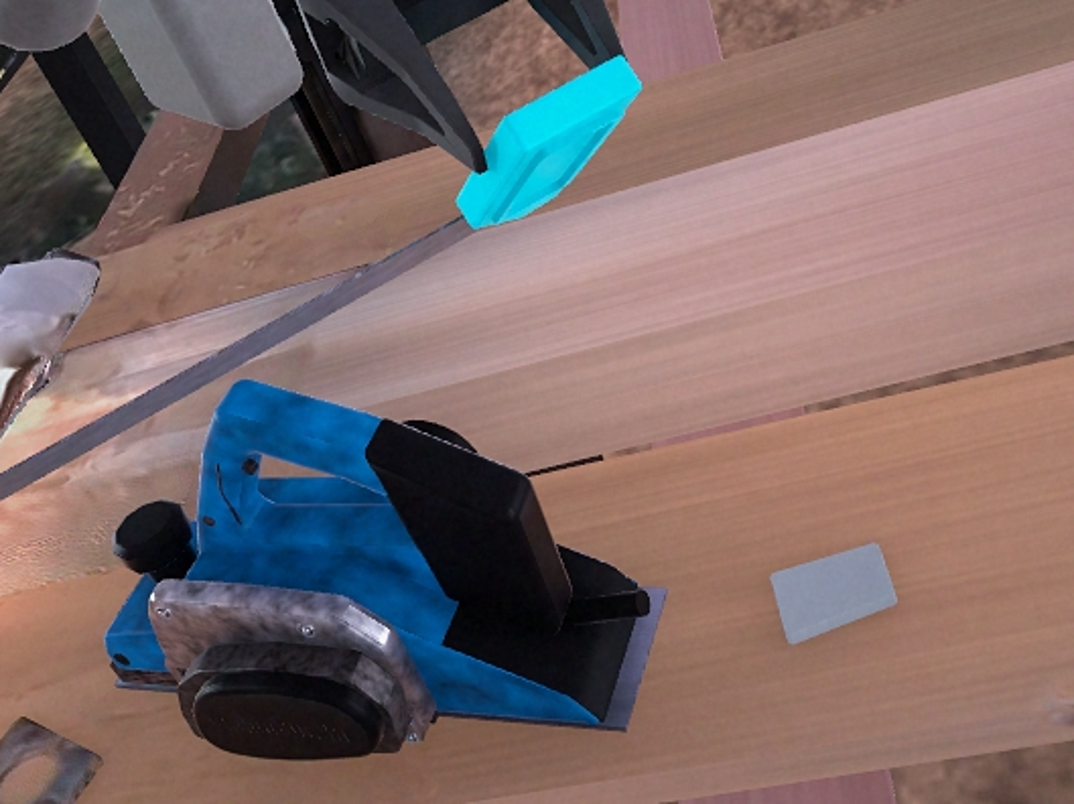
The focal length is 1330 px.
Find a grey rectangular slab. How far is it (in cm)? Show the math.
Pixel: (837, 587)
Edge pixels: (779, 609), (889, 573)
Span in pixels = sqrt((889 - 779)^2 + (609 - 573)^2) = 116 px
Real span: about 4.9 cm
Distance = focal length * real span / span in pixels = 1330 * 4.9 / 116 = 56.2 cm
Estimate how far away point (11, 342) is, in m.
0.84
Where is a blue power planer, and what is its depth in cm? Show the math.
Pixel: (329, 575)
Edge pixels: (113, 537), (647, 661)
Span in pixels = sqrt((647 - 113)^2 + (661 - 537)^2) = 548 px
Real span: about 26.1 cm
Distance = focal length * real span / span in pixels = 1330 * 26.1 / 548 = 63.3 cm
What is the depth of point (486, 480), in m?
0.54
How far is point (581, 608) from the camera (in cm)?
57.0
